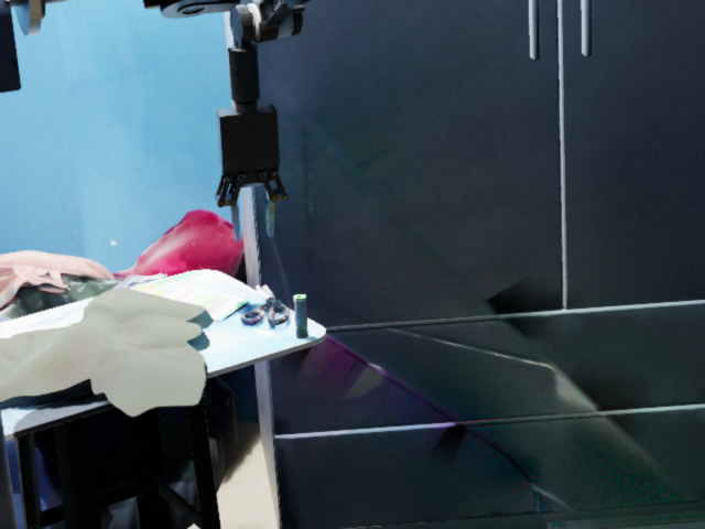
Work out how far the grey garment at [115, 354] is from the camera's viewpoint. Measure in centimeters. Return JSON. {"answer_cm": 267}
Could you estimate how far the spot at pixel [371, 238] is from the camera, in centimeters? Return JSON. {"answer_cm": 305}
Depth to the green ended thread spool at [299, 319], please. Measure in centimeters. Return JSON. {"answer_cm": 282}
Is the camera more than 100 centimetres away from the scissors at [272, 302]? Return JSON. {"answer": true}
